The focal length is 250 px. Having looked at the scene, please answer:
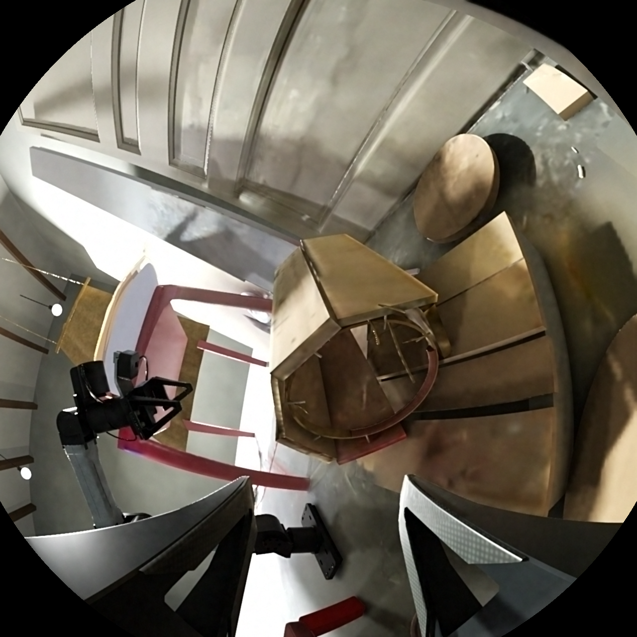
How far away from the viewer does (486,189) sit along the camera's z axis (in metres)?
0.216

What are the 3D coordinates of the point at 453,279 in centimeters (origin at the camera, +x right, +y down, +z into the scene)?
(11.9, -3.4, 20.1)

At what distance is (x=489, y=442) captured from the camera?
12.6cm

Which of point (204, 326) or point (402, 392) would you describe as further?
point (204, 326)

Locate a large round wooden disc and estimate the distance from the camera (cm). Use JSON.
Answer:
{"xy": [444, 182], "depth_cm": 29.5}

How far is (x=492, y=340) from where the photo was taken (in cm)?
15.1

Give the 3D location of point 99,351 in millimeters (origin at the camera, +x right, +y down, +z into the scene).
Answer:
(-480, 73, 405)

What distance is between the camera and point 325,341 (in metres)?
0.138

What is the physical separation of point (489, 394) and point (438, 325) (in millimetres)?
66

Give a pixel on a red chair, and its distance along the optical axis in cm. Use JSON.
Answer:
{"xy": [163, 328], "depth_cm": 68.9}

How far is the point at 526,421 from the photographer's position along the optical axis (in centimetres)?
10.6

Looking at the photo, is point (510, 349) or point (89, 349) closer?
point (510, 349)

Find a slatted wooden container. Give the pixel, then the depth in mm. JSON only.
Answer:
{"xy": [341, 407], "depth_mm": 256}

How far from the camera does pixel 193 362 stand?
1.201 m

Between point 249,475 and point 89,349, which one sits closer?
point 249,475

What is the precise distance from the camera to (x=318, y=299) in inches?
6.23

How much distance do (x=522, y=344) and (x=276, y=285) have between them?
229mm

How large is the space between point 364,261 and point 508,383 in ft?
0.499

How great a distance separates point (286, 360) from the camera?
13.9 cm

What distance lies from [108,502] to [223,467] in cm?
28.9
